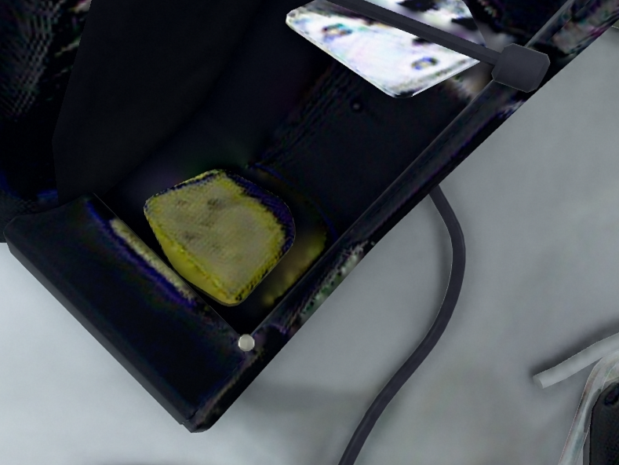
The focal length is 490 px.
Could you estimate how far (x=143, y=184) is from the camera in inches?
5.30

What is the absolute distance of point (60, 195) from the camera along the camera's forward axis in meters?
0.116

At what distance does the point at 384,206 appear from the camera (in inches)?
4.93

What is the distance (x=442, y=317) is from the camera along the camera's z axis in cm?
17.0

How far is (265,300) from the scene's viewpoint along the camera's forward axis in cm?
13.4

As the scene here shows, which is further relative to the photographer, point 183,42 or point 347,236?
point 347,236

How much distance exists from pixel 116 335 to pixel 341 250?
0.060 metres

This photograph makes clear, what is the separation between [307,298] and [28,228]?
0.073 metres

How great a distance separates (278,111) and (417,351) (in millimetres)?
93

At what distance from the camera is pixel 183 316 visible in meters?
0.119

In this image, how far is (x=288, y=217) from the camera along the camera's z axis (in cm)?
13.4

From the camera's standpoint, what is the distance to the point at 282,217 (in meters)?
0.133

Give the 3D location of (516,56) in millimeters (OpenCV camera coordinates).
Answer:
(37, -32, 90)

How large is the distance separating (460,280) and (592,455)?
6.9 cm

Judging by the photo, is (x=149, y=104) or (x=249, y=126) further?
(x=249, y=126)

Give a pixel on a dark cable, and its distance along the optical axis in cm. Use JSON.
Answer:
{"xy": [452, 291], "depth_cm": 16.8}

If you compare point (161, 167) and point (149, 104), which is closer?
point (149, 104)

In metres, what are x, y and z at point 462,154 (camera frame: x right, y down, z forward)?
(0.035, -0.018, 0.113)

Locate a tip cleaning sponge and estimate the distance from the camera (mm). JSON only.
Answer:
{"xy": [215, 236], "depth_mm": 129}
